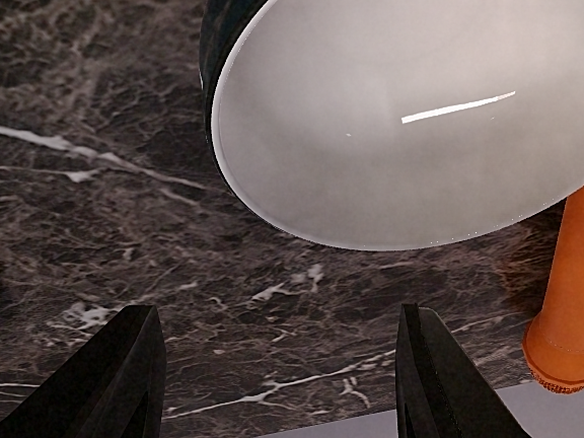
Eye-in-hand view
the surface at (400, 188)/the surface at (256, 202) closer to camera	The surface at (256, 202).
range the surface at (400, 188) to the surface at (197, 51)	3.1 inches.
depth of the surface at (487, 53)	7.7 inches.
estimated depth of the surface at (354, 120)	8.1 inches.
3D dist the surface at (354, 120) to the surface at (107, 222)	4.8 inches.
